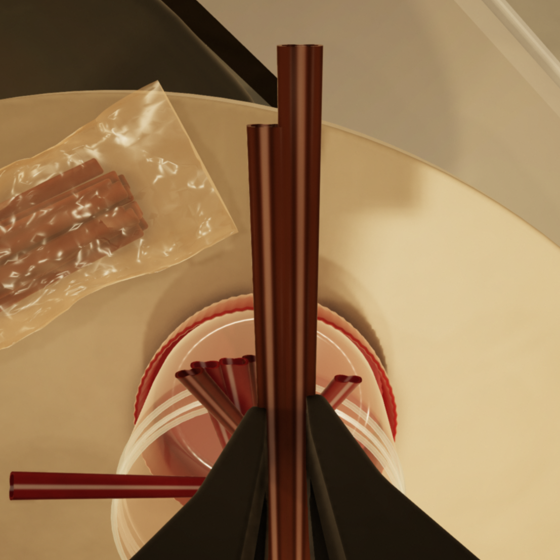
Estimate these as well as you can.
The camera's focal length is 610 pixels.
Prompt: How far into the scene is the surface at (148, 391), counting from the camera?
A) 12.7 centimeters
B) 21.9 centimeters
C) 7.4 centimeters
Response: B) 21.9 centimeters

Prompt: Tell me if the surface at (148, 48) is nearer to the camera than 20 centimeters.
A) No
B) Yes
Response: A) No

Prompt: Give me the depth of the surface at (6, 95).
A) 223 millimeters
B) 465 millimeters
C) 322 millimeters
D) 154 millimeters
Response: B) 465 millimeters

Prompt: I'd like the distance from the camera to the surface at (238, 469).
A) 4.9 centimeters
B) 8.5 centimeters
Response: B) 8.5 centimeters

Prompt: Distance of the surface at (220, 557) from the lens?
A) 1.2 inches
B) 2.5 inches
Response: B) 2.5 inches

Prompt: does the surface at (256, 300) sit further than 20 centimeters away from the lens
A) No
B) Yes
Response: A) No

